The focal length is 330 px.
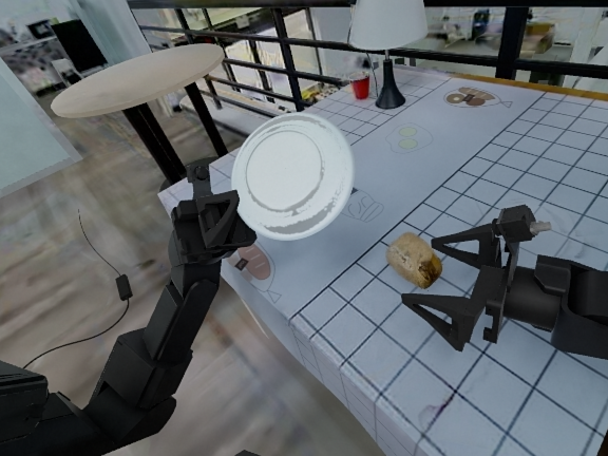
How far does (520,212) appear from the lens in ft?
0.89

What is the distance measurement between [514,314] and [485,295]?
1.70 inches

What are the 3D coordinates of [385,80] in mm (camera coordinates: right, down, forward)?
(255, -453, 978)

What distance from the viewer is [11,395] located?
0.17 metres

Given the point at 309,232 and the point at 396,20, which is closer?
the point at 309,232

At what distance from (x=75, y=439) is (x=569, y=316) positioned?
57.6cm

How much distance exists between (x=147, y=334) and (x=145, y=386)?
80mm

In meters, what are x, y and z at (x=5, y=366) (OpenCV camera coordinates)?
(-0.160, 0.075, 0.195)

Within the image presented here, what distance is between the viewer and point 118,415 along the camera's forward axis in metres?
0.55

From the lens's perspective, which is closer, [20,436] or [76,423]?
[20,436]

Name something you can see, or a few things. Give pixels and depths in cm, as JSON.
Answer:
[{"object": "cup", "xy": [363, 91], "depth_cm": 106.3}, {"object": "table lamp", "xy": [372, 35], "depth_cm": 83.0}, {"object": "white plate", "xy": [269, 175], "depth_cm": 37.4}]

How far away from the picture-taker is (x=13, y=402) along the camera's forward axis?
172mm

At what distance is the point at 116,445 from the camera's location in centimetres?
52.7

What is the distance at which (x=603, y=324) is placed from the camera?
0.845 feet

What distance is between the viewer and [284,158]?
37.1 centimetres

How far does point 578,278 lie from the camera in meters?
0.30

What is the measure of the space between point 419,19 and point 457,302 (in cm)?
81.4

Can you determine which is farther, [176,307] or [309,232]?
[176,307]
